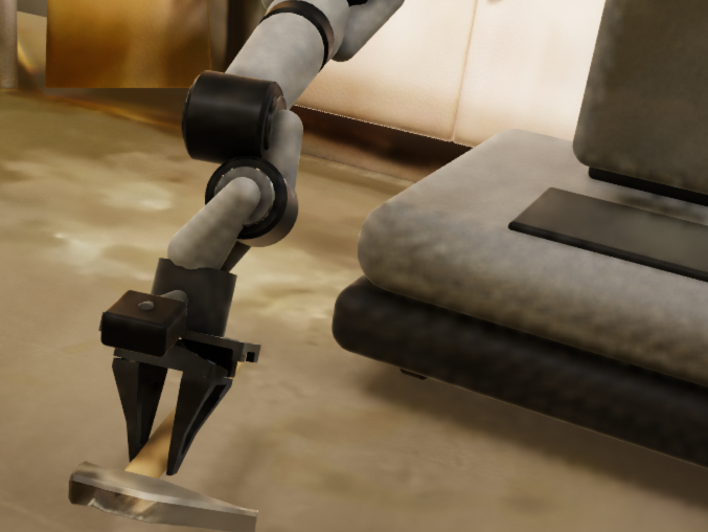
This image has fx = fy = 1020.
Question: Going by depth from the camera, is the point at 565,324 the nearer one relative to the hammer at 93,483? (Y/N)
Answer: N

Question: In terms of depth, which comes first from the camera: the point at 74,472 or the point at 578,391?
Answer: the point at 74,472

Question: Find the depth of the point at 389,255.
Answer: about 0.935 metres

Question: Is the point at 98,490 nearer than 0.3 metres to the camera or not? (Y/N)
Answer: N

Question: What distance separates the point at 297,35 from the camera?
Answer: about 0.803 metres

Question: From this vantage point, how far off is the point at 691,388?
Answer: about 0.868 metres

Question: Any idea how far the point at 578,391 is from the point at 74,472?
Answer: about 0.444 metres

